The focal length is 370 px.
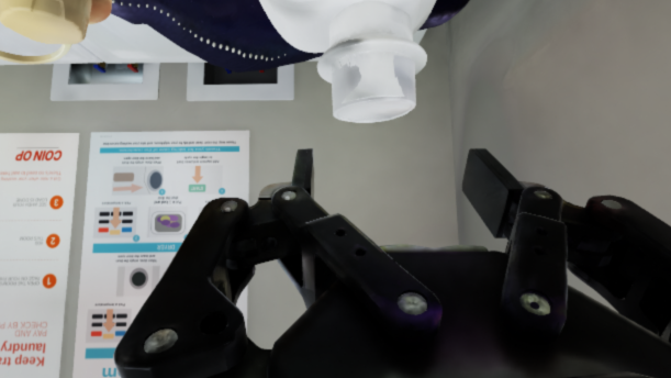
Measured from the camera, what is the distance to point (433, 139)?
933 mm

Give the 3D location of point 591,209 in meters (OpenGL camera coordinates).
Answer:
(0.080, -0.006, -0.118)

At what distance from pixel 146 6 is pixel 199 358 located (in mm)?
478

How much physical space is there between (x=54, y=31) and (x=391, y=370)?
24.1 centimetres

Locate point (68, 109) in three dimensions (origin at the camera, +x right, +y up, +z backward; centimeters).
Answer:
(-68.4, 20.4, -91.0)

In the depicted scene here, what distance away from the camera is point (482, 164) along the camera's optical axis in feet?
0.487

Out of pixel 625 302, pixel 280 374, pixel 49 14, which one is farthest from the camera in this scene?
pixel 49 14

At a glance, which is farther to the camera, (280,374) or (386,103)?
(386,103)

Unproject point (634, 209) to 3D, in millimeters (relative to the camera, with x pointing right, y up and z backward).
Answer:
(90, -6, -114)

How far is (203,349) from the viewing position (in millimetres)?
70

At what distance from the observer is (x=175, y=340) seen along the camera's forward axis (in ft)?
0.233

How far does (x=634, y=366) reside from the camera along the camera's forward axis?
0.236 ft

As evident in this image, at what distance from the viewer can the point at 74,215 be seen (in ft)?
2.898

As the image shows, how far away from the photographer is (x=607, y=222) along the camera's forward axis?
11.3cm

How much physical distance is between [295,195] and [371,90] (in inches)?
4.52

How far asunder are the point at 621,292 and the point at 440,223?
2.676 ft

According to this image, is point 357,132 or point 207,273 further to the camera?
point 357,132

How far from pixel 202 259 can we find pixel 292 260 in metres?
0.039

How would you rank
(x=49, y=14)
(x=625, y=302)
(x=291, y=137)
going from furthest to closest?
(x=291, y=137)
(x=49, y=14)
(x=625, y=302)

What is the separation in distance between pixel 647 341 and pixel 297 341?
2.77 inches

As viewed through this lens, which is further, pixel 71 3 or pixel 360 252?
pixel 71 3

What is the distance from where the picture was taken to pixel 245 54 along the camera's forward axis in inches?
17.75

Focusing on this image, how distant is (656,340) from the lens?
0.254ft
